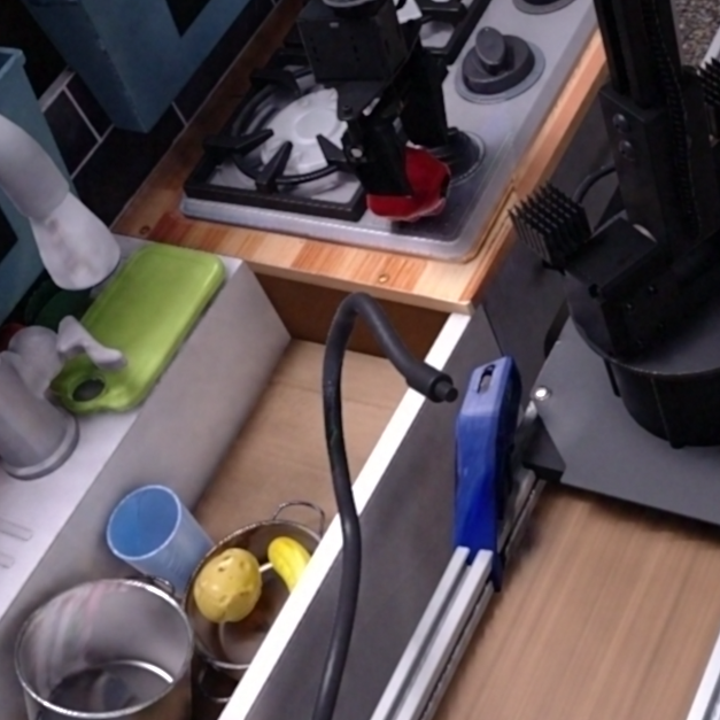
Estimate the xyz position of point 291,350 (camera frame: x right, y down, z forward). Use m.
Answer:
(-0.046, -0.006, 0.871)

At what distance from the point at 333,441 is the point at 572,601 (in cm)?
13.7

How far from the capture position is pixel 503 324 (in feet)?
2.592

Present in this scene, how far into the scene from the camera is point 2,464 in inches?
30.18

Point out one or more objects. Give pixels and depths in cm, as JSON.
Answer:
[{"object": "yellow potato", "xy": [221, 581], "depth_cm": 72.8}, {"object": "tall metal pot", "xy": [106, 697], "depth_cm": 74.1}, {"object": "knob", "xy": [497, 69], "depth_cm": 80.5}]

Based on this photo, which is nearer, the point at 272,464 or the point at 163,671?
the point at 163,671

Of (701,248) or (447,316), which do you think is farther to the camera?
(447,316)

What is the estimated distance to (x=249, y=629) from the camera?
75.1cm

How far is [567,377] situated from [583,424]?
31 millimetres

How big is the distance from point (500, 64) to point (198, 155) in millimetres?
223

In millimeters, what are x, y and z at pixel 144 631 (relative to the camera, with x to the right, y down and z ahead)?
(-124, 156, 745)

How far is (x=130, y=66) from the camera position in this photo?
2.673ft

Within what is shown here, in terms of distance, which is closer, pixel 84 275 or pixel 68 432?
pixel 84 275

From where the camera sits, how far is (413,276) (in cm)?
76.1

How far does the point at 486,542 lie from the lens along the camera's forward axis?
0.607 meters

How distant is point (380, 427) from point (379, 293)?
0.089m

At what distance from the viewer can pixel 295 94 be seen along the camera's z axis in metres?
0.856

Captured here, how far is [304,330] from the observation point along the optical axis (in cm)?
85.9
